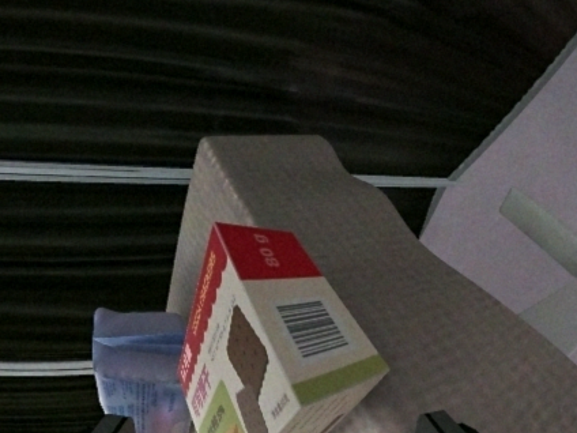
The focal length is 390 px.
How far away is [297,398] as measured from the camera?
0.420 feet

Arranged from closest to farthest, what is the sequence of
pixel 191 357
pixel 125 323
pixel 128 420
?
pixel 128 420 → pixel 191 357 → pixel 125 323

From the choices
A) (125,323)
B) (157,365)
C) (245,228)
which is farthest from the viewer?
(125,323)

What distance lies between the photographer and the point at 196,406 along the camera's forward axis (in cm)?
22.9

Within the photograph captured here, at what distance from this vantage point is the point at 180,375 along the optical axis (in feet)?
0.851

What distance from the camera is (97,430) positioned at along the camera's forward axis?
0.269ft

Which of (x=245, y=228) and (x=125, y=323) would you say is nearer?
(x=245, y=228)

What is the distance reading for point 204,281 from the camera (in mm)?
201

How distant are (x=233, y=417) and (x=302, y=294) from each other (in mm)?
74

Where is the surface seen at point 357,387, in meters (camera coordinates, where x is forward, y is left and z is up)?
(0.142, -0.027, -0.067)

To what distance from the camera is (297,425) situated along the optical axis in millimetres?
142

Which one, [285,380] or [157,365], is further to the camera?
[157,365]

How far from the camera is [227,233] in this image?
0.607ft

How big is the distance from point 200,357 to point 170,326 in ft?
0.625

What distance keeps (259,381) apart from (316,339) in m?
0.029

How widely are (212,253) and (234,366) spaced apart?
56 millimetres

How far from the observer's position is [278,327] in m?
0.151

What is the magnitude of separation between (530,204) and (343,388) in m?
0.760

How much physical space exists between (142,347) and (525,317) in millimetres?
404

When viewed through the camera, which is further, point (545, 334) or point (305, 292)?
point (545, 334)

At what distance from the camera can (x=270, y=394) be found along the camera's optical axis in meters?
0.143

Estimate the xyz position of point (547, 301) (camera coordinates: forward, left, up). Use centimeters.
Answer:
(41.4, -32.8, -11.7)

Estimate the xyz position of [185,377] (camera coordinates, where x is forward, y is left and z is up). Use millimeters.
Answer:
(247, 68, -112)
